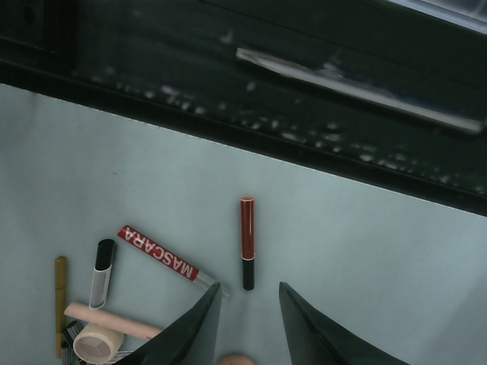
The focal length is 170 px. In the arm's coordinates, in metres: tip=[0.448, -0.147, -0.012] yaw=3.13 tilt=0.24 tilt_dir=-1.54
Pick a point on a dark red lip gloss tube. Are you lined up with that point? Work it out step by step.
Dark red lip gloss tube: at (248, 239)
Going straight down, the gripper lands at: (248, 235)
Offset right in the picture ≈ 0.000 m
Offset up in the picture ≈ -0.005 m
Picture right, in the arm's axes = (cos(yaw), sin(yaw)) = (cos(3.13), sin(3.13)) = (-1.000, 0.012)
Picture up, in the arm's axes = (-sin(yaw), cos(yaw)) = (-0.012, -1.000)
Move = offset right * picture right + offset up * picture up = 0.000 * (-1.000, 0.012) + (-0.005) * (-0.012, -1.000) = (0.000, 0.005) m
Target = tip + move = (0.448, -0.147) + (0.000, 0.005) = (0.448, -0.142) m
Distance to move = sqrt(0.000^2 + 0.005^2) = 0.005 m
Lined up (within 0.02 m)? 0.005 < 0.02, so yes
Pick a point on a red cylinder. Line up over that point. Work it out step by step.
Red cylinder: at (153, 248)
Going straight down, the gripper lands at: (248, 235)
Offset right in the picture ≈ -0.099 m
Offset up in the picture ≈ -0.018 m
Picture right, in the arm's axes = (cos(yaw), sin(yaw)) = (cos(3.13), sin(3.13)) = (-1.000, 0.012)
Picture up, in the arm's axes = (-sin(yaw), cos(yaw)) = (-0.012, -1.000)
Move = offset right * picture right + offset up * picture up = -0.099 * (-1.000, 0.012) + (-0.018) * (-0.012, -1.000) = (0.099, 0.017) m
Target = tip + move = (0.448, -0.147) + (0.099, 0.017) = (0.547, -0.130) m
Distance to move = sqrt(0.099^2 + 0.017^2) = 0.100 m
Lined up before moving (within 0.02 m)? 0.100 >= 0.02, so no
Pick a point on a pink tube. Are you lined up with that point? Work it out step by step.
Pink tube: at (127, 329)
Going straight down, the gripper lands at: (248, 235)
Offset right in the picture ≈ -0.143 m
Offset up in the picture ≈ -0.127 m
Picture right, in the arm's axes = (cos(yaw), sin(yaw)) = (cos(3.13), sin(3.13)) = (-1.000, 0.012)
Picture up, in the arm's axes = (-sin(yaw), cos(yaw)) = (-0.012, -1.000)
Move = offset right * picture right + offset up * picture up = -0.143 * (-1.000, 0.012) + (-0.127) * (-0.012, -1.000) = (0.145, 0.125) m
Target = tip + move = (0.448, -0.147) + (0.145, 0.125) = (0.593, -0.022) m
Distance to move = sqrt(0.145^2 + 0.125^2) = 0.191 m
Lined up (within 0.02 m)? 0.191 >= 0.02, so no
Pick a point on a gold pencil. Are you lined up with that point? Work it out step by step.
Gold pencil: at (63, 276)
Going straight down, the gripper lands at: (248, 235)
Offset right in the picture ≈ -0.212 m
Offset up in the picture ≈ -0.060 m
Picture right, in the arm's axes = (cos(yaw), sin(yaw)) = (cos(3.13), sin(3.13)) = (-1.000, 0.012)
Picture up, in the arm's axes = (-sin(yaw), cos(yaw)) = (-0.012, -1.000)
Move = offset right * picture right + offset up * picture up = -0.212 * (-1.000, 0.012) + (-0.060) * (-0.012, -1.000) = (0.213, 0.057) m
Target = tip + move = (0.448, -0.147) + (0.213, 0.057) = (0.661, -0.090) m
Distance to move = sqrt(0.213^2 + 0.057^2) = 0.220 m
Lined up (within 0.02 m)? 0.220 >= 0.02, so no
